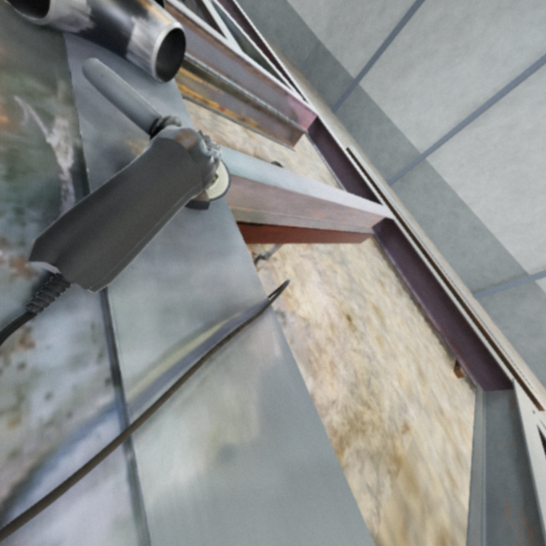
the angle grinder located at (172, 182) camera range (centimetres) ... 21
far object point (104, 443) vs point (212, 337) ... point (212, 337)
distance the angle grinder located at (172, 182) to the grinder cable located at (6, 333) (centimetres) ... 18
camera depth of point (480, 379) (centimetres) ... 117
